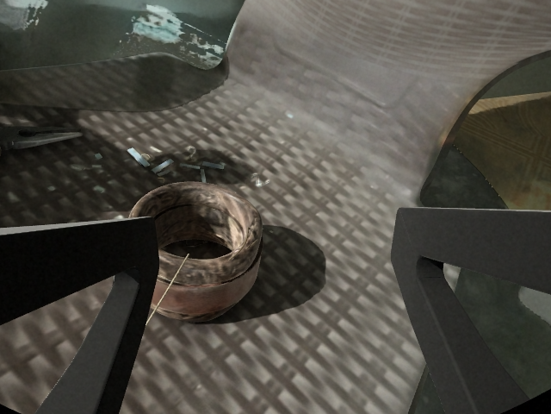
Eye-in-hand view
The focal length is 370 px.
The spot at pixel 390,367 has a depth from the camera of 248 mm.
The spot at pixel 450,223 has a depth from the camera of 66 mm.
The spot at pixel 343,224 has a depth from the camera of 376 mm.
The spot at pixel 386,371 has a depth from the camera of 246 mm.
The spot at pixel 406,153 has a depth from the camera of 404 mm.
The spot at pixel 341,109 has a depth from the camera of 438 mm.
